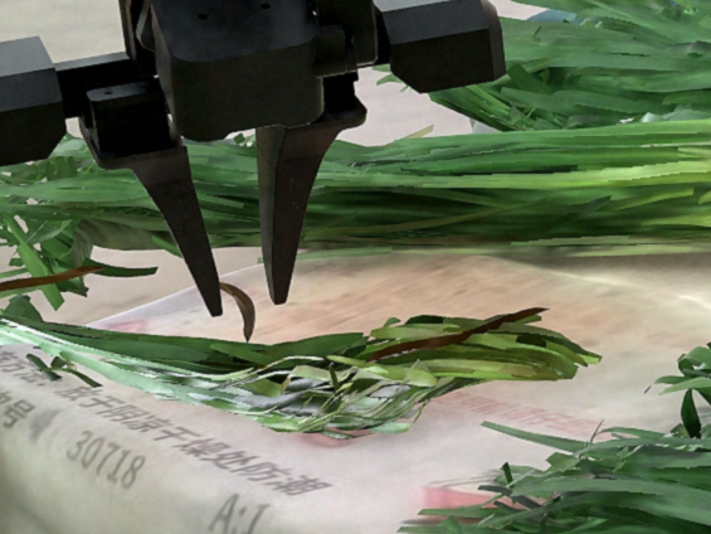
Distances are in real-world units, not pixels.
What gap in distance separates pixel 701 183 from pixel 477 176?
84 millimetres

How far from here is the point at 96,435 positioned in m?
1.15

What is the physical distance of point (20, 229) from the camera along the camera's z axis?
1.44 meters

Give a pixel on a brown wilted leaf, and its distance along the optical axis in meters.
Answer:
[248,306], 1.175 meters

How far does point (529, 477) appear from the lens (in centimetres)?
105.4

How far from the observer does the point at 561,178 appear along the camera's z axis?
1.25 metres

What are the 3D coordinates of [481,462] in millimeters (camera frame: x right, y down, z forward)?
(40, 62, 1085)

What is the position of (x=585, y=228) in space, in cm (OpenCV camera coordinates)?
(8.5, -1.4, 126.0)

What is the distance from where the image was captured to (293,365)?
1166 mm

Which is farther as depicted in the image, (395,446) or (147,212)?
(147,212)

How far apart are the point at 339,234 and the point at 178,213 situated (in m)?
0.17

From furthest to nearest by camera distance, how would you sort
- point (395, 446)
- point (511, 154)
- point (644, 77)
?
point (644, 77) → point (511, 154) → point (395, 446)

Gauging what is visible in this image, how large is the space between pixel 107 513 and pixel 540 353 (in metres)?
0.15

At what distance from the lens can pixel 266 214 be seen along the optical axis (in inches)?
45.92

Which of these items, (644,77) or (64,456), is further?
(644,77)

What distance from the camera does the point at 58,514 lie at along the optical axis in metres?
1.15

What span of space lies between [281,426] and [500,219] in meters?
0.18

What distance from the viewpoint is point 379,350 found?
110.8 centimetres
